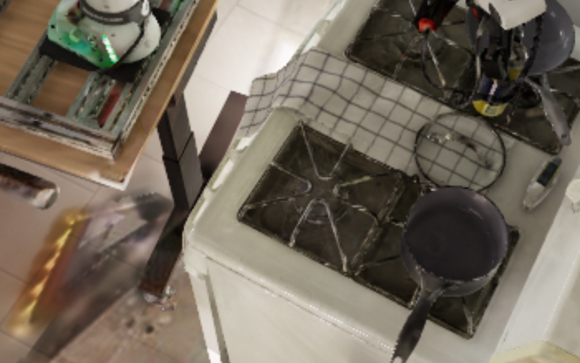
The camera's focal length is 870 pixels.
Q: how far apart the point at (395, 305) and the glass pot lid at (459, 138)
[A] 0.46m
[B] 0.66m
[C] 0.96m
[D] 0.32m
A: D
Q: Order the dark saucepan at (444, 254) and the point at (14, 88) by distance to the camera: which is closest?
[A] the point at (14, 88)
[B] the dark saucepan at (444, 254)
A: B
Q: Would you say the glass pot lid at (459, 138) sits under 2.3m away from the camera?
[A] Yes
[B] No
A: A
